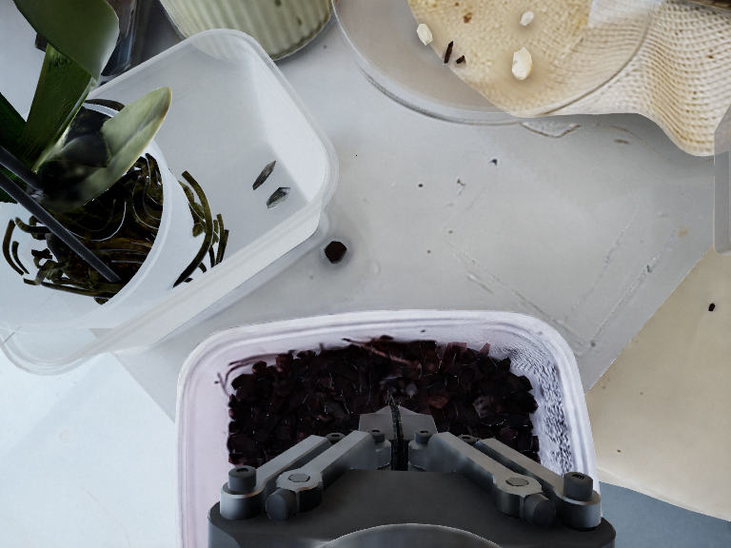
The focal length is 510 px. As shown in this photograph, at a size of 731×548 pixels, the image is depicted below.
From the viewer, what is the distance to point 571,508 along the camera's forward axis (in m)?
0.11

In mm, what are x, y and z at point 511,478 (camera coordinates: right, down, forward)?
(35, 49, 124)

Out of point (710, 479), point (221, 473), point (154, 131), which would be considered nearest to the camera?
point (154, 131)

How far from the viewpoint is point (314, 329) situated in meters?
0.27

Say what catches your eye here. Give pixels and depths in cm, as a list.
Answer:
- off-white fleck (520, 67): 34.5 cm

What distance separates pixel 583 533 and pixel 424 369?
0.601ft

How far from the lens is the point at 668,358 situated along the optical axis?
2.043ft

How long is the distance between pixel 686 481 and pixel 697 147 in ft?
1.50

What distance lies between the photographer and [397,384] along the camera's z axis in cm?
29.0

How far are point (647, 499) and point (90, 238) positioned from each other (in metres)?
0.84

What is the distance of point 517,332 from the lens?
26.2cm

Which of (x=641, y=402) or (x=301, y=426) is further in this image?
(x=641, y=402)

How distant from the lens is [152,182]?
271 millimetres

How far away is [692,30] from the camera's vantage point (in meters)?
0.35

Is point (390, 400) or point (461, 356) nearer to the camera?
point (390, 400)

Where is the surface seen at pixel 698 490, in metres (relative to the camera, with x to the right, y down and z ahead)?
(0.384, 0.250, 0.595)

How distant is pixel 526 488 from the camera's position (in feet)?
0.39

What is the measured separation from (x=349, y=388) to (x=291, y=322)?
5.7cm
